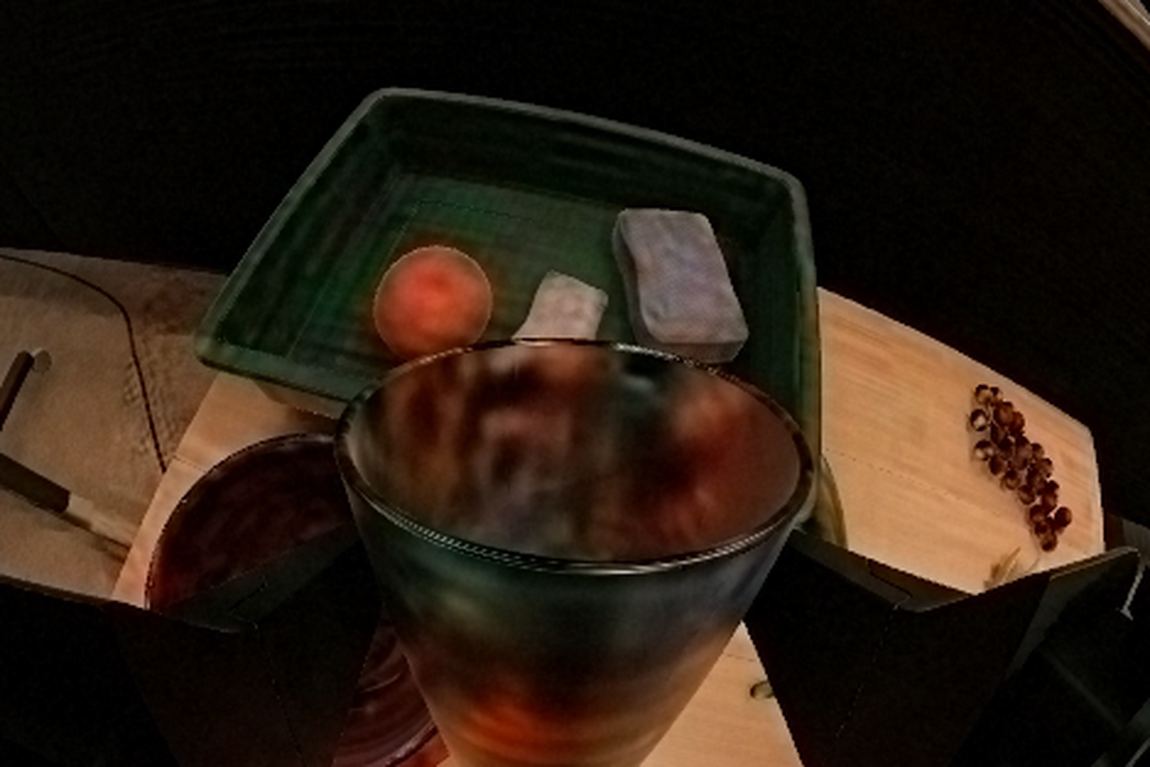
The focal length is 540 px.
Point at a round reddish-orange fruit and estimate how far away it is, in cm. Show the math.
Pixel: (427, 322)
Opposite edges: (375, 314), (490, 285)
Apparent size = sqrt((490 - 375)**2 + (314 - 285)**2) = 119 px
Physical size ~ 6.6 cm
Depth = focal length * physical size / apparent size = 540 * 6.6 / 119 = 29.9 cm
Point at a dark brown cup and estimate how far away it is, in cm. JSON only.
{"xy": [646, 542], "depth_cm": 12.4}
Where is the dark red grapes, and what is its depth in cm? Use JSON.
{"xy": [1018, 461], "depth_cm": 28.6}
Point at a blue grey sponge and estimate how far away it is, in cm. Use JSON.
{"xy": [675, 256], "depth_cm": 33.6}
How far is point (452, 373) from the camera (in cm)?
11.1
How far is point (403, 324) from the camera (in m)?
0.280
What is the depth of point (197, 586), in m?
0.216
